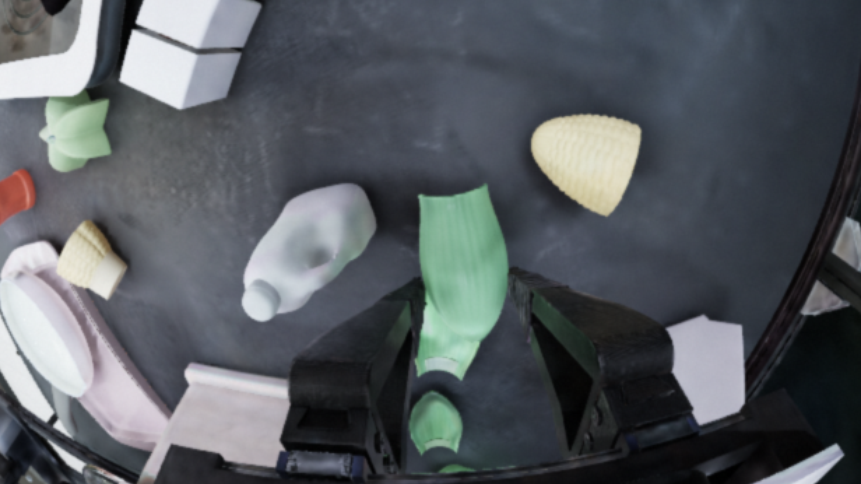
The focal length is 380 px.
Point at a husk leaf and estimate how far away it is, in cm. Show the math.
Location: (464, 288)
Endpoints: (422, 273), (507, 258)
Apparent size = √((507 − 422)² + (273 − 258)²) = 86 px
Physical size ≈ 3.3 cm
Distance from the camera = focal length × physical size ÷ apparent size = 380 × 3.3 ÷ 86 = 14.6 cm
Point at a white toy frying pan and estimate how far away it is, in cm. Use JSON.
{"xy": [59, 346], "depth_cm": 19.2}
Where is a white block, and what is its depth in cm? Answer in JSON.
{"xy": [197, 4], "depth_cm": 8.8}
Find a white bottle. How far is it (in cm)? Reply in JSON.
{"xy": [285, 277], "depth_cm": 10.8}
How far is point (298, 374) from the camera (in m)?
0.075
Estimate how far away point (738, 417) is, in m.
0.067
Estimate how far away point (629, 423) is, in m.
0.067
